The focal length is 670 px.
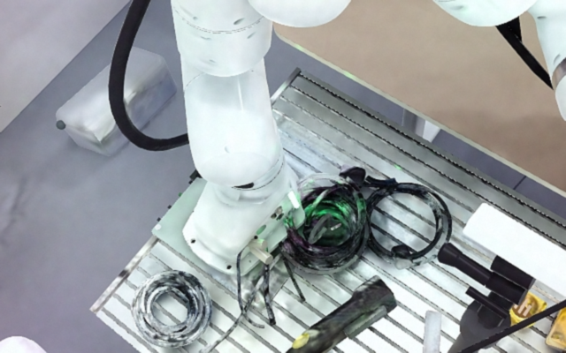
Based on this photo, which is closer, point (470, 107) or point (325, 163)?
point (470, 107)

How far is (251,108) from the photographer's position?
82.0 centimetres

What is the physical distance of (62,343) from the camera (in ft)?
6.296

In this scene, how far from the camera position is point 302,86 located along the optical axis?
1.300 m

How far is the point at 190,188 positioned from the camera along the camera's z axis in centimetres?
122.7

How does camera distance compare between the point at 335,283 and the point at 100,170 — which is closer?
the point at 335,283

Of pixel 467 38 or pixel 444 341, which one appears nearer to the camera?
pixel 444 341

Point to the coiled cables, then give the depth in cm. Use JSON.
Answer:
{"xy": [313, 273], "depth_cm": 110.9}

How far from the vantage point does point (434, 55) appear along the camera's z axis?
1.141m

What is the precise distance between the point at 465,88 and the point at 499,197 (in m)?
0.202

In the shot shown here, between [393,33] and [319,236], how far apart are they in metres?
0.378

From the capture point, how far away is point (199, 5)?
25.84 inches

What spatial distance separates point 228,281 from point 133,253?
93.6 centimetres

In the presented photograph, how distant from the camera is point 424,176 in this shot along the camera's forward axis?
119.5 cm

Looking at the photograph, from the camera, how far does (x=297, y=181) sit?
1.159m

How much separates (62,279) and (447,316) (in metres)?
1.295

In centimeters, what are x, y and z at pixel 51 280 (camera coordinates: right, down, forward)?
(-68.7, 30.9, 200.2)

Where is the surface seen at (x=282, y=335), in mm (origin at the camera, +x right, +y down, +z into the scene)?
(-1, 261, 1101)
